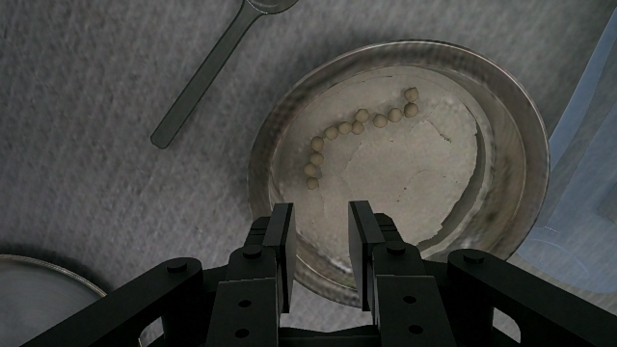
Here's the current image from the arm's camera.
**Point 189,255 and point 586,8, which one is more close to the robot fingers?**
point 189,255

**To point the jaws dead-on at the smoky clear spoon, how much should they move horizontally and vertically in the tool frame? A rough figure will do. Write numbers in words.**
eight centimetres to the left / two centimetres up

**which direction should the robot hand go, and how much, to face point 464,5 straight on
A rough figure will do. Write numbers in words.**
seven centimetres to the right / eight centimetres up

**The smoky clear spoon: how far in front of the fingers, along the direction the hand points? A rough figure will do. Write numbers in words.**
eight centimetres

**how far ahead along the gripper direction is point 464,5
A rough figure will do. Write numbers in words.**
eight centimetres

